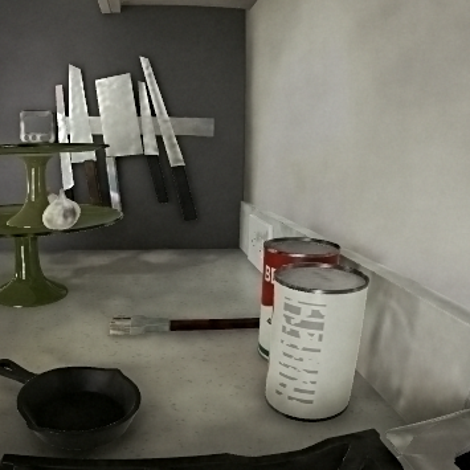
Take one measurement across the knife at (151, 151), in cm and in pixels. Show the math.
True size ~ 23.2 cm
Opposite edges: (139, 91), (162, 202)
Size in pixels = sqrt((162 - 139)**2 + (202 - 91)**2) = 113 px
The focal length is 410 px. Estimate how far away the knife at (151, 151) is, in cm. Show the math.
Distance = focal length * true size / size in pixels = 410 * 23.2 / 113 = 84.2 cm
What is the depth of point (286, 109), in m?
0.612
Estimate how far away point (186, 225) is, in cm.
85.2
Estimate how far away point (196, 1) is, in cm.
76.3
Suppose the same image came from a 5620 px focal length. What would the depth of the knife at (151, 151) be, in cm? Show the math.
Distance = focal length * true size / size in pixels = 5620 * 23.2 / 113 = 1153.8 cm
